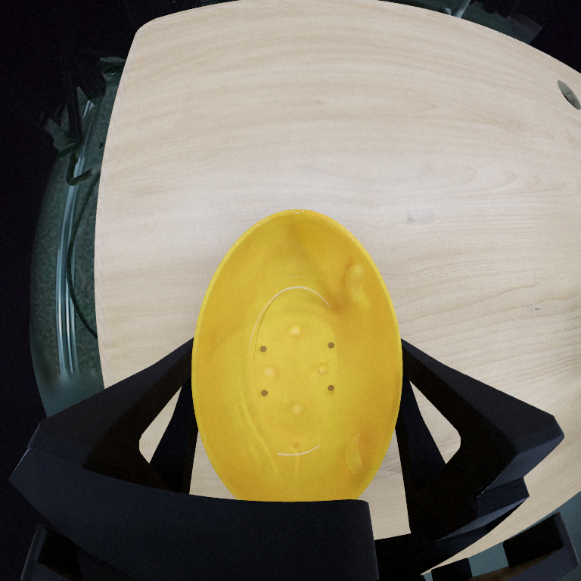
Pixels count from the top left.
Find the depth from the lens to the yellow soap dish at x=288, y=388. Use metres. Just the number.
0.131

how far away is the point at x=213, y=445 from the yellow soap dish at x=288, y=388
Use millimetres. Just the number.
45

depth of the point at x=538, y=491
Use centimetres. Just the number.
16.3

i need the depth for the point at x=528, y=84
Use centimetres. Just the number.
19.4

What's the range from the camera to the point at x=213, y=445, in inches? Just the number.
3.9

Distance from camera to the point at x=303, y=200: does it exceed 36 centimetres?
no

